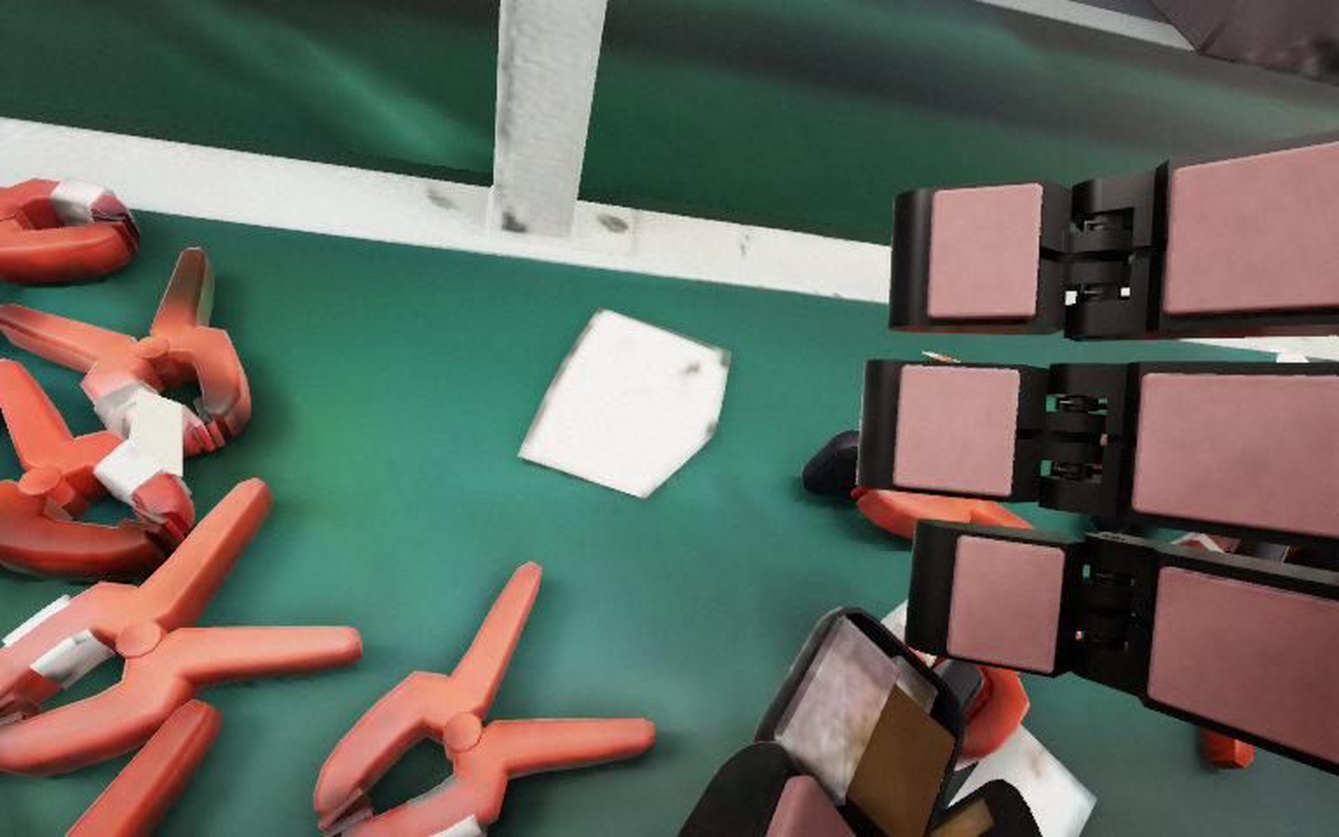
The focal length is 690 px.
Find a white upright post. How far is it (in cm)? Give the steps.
Position in the image: (546, 70)
Edges: (497, 117), (587, 124)
Span in the image = √((587 − 497)² + (124 − 117)²) = 90 px
Physical span ≈ 3.4 cm
Depth = focal length × physical span ÷ span in the image = 690 × 3.4 ÷ 90 = 26.1 cm
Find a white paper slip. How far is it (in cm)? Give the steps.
Position in the image: (640, 398)
Edges: (552, 379), (714, 433)
Span in the image = √((714 − 552)² + (433 − 379)²) = 171 px
Physical span ≈ 6.5 cm
Depth = focal length × physical span ÷ span in the image = 690 × 6.5 ÷ 171 = 26.2 cm
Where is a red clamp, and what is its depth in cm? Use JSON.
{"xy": [46, 443], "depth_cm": 19.7}
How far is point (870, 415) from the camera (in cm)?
14.0
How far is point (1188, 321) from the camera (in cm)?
11.2
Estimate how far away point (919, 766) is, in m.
0.12
